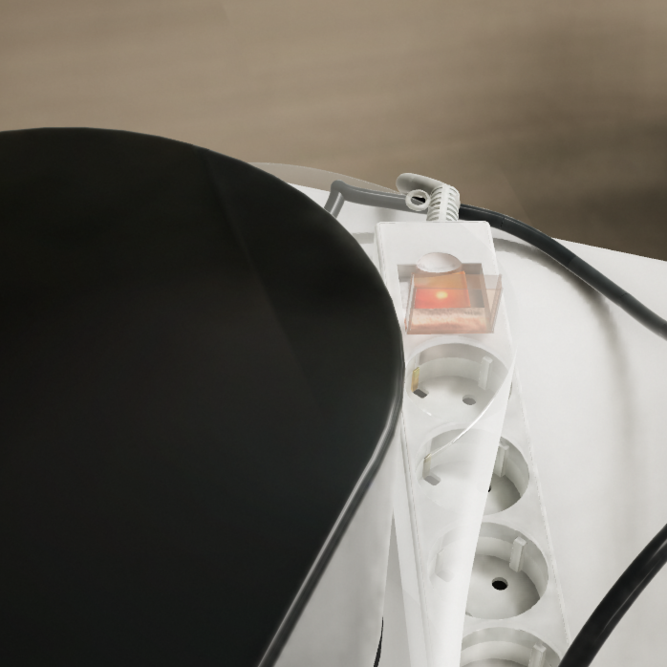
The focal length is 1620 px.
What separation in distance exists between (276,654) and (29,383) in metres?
0.06

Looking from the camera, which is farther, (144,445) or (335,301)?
(335,301)

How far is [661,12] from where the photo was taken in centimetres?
215.9

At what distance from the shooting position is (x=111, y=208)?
253 mm

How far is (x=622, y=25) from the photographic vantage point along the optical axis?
2135 mm

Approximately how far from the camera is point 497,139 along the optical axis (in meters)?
1.95

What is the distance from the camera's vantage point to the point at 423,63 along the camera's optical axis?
6.753ft

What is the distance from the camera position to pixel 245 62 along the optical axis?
2.05 m

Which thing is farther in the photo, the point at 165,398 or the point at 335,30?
the point at 335,30

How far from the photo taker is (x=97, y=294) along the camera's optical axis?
24.0 centimetres

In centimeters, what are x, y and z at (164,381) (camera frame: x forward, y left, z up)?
(22.8, 2.4, -0.7)

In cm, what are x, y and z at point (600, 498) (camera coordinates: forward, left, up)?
(59.9, -9.9, -6.1)

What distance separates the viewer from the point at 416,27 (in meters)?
2.12

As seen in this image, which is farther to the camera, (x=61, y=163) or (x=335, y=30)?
(x=335, y=30)

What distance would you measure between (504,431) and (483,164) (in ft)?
4.52

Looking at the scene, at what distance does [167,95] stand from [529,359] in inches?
55.35

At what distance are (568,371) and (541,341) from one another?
0.74 inches

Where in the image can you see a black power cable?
(651, 558)
